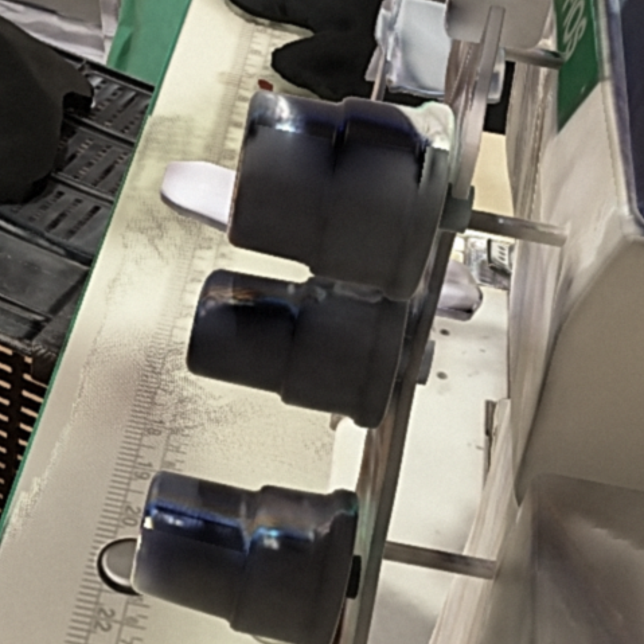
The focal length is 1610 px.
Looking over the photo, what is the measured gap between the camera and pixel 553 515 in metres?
0.300

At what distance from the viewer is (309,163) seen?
0.248 m

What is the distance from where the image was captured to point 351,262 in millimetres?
254

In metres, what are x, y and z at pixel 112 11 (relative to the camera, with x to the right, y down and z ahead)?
(-0.214, -0.317, 1.629)

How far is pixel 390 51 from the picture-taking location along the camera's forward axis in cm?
33.0

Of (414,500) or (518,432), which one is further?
(414,500)

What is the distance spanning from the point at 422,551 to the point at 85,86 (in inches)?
31.46

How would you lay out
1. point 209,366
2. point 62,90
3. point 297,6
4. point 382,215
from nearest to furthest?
1. point 382,215
2. point 209,366
3. point 297,6
4. point 62,90

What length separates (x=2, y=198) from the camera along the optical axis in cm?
100.6

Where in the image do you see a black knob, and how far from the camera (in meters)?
[328, 332], 0.267 meters

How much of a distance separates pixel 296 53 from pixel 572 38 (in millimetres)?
511

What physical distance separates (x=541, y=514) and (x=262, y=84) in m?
0.572

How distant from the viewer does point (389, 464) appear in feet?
0.915

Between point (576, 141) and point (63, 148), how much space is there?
783 mm

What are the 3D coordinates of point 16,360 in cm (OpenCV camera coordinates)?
(-25.2, 3.2, 132.3)

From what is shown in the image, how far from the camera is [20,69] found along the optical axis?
3.391ft

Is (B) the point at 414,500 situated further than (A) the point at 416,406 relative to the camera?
No

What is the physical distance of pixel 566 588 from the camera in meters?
0.286
